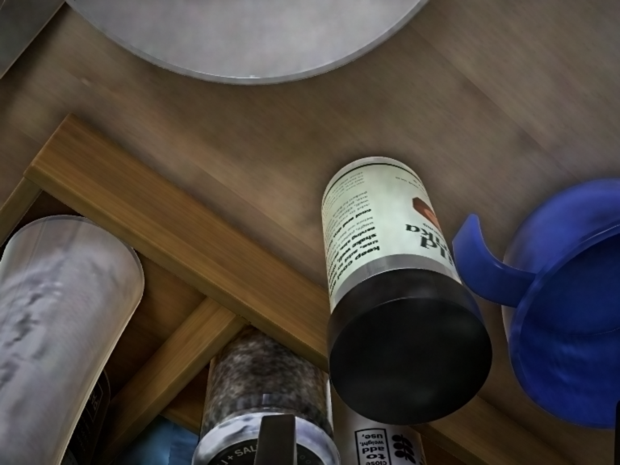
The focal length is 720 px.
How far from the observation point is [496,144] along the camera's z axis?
30.4 cm

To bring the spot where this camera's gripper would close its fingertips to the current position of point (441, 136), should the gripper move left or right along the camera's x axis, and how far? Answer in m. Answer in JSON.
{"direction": "right", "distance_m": 0.024}

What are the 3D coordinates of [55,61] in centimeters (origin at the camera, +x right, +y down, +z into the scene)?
(-10.0, -6.7, 28.1)

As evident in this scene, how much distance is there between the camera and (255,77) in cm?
23.2

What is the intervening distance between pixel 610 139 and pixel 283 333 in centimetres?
16.1

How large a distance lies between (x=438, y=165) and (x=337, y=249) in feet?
0.250

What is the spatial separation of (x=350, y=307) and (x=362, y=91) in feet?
0.357

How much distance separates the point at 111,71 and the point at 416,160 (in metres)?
0.130

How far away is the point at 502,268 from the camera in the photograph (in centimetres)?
27.3

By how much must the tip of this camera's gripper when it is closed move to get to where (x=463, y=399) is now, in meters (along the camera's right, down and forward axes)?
(0.018, 0.007, 0.064)

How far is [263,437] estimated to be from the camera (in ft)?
0.467

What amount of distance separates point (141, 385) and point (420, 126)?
169 millimetres

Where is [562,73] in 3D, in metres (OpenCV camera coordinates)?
(0.102, -0.064, 0.290)

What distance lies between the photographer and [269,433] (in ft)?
0.472

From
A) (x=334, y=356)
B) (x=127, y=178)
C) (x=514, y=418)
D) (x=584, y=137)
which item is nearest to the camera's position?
(x=334, y=356)

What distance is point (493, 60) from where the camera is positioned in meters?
0.286

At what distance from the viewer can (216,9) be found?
0.803ft

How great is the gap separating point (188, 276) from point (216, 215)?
5.1 cm

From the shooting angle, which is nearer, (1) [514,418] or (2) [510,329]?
(2) [510,329]

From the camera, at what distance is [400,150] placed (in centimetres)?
30.4

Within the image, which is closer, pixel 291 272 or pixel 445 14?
pixel 445 14

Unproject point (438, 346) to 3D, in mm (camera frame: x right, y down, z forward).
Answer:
(39, 35, 217)

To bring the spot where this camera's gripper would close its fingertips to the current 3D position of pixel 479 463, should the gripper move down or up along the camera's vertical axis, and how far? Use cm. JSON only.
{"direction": "down", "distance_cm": 5.8}

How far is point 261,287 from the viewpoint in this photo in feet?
0.962

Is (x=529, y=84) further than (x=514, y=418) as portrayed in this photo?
No

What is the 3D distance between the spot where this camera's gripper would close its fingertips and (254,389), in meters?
0.118

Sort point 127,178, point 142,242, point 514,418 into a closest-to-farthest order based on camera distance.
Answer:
1. point 142,242
2. point 127,178
3. point 514,418
